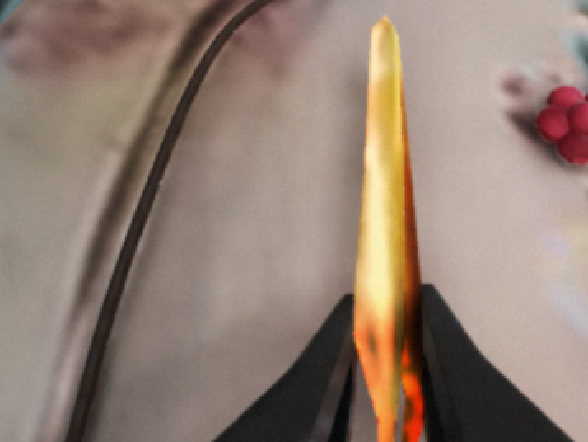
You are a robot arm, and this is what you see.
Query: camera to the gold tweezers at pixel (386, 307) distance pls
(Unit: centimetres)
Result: Roughly 10.4 centimetres from the viewpoint.
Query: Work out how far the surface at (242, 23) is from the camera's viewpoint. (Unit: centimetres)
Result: About 16.9 centimetres.
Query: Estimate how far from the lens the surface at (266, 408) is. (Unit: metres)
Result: Approximately 0.072 metres.
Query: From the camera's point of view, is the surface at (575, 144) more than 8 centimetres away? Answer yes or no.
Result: yes
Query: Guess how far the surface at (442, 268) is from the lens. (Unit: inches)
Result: Roughly 5.3 inches.
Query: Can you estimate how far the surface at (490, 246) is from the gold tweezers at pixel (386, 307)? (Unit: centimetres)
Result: Best guess: 4.9 centimetres.
